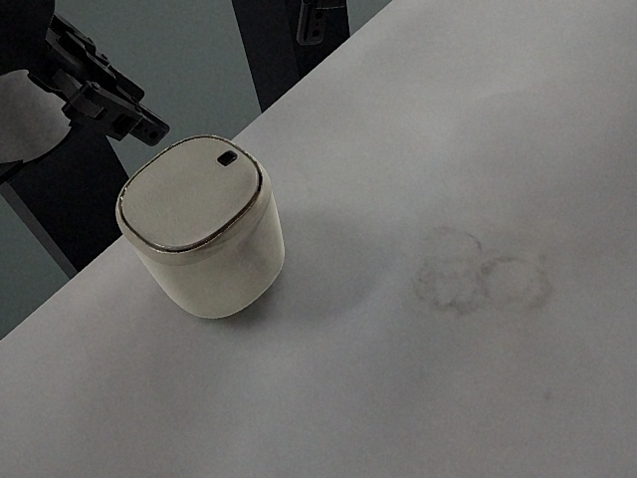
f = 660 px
From the look of it, the spot at [271, 23] is 112 cm from the camera.
From where the picture was taken, the cream trash bin near [188, 232] is about 58 cm away.
From the lens, the spot at [198, 119] is about 204 cm away.
The Euclidean distance from the spot at [198, 119] to the cream trash bin near [188, 232] measures 152 cm.
Going straight from the spot at [183, 374] to the spot at [183, 470] covers 9 cm.
The depth of the spot at [183, 374] is 65 cm.
The camera is separated from the spot at [165, 61] by 222 cm.
The spot at [338, 177] is more remote from the camera than the spot at [270, 377] by 13 cm.
